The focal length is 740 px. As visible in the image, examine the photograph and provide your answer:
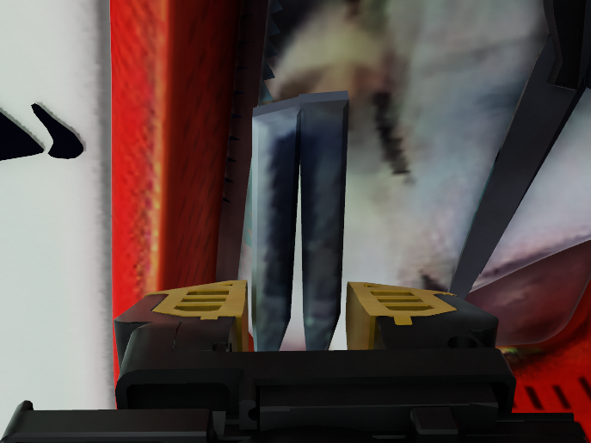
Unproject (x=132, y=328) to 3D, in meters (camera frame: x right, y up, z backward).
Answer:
(-0.033, -0.022, -0.149)

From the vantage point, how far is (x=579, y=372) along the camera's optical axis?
41.1 cm

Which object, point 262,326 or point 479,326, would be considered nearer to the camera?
point 479,326

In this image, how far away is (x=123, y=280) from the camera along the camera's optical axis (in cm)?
25.6

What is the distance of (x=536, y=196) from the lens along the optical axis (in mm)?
342

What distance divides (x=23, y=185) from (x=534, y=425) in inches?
7.17

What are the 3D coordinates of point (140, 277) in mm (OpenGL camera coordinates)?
(-54, -19, -255)

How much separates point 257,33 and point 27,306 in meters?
0.144

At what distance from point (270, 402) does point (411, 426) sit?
0.078 ft

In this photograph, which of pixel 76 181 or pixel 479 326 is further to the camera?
pixel 76 181

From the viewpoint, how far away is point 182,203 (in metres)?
0.271

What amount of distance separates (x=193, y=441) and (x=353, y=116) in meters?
0.207

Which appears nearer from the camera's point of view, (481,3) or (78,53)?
(78,53)

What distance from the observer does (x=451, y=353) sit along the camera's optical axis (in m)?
0.134

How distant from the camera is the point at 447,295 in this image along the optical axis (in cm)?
18.7

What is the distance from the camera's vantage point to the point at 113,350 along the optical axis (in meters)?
0.277

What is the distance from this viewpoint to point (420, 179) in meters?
0.327
